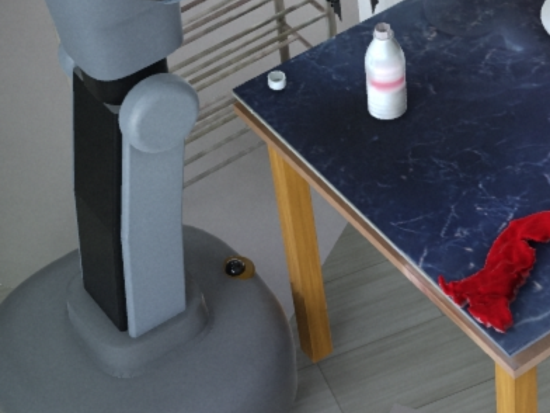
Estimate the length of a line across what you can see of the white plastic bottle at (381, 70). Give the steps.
Actual size ≈ 6.7 cm
Opposite edges: (366, 71), (405, 70)
Size in the image = √((405 - 366)² + (71 - 70)²) = 39 px
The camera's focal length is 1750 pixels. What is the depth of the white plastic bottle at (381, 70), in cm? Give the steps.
Depth = focal length × actual size / size in the image = 1750 × 6.7 / 39 = 300.6 cm
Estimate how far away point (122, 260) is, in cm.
319.3
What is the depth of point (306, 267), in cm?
347.2
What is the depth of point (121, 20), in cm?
282.6
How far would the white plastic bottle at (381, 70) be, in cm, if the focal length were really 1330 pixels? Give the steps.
Depth = focal length × actual size / size in the image = 1330 × 6.7 / 39 = 228.5 cm
